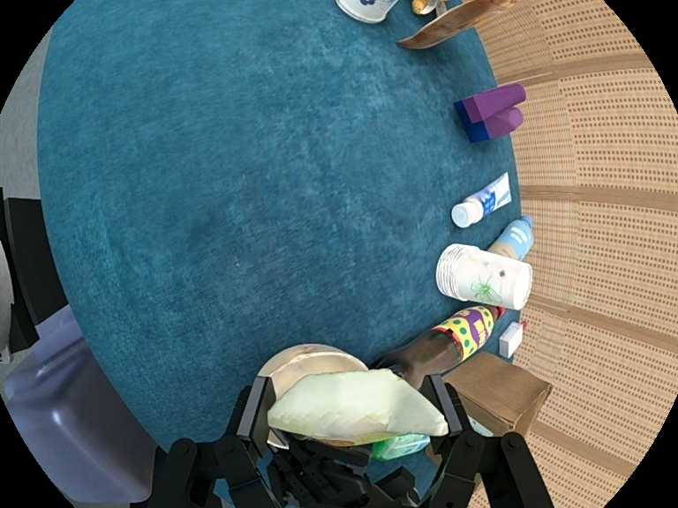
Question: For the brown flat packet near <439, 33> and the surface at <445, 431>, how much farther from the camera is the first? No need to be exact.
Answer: 0.15m

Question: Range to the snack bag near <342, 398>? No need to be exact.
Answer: 0.09m

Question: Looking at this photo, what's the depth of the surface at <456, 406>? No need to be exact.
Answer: 0.09m

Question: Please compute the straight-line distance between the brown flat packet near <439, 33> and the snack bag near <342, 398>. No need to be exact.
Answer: 0.38m

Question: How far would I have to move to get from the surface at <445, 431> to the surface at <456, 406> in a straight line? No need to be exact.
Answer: 0.03m

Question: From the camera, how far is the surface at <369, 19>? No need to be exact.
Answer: 0.22m

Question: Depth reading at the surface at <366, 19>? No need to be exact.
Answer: 0.22m

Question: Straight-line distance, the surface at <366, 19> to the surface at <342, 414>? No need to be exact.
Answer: 0.39m

